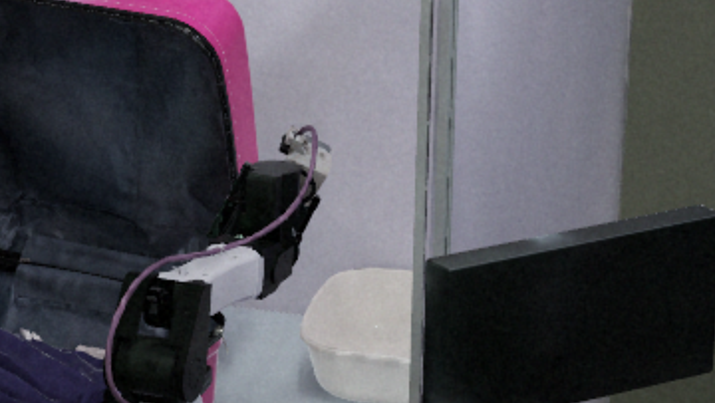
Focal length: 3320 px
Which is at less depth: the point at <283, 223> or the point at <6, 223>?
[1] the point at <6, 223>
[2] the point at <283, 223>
2

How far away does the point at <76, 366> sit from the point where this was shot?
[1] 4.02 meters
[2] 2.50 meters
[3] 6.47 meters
1

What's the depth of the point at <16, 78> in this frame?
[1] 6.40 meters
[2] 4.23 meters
2

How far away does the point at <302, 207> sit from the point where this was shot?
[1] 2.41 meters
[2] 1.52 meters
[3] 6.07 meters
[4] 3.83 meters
4

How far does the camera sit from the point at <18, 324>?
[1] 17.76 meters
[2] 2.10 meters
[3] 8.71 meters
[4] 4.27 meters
4

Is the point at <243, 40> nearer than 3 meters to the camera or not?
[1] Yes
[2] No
2

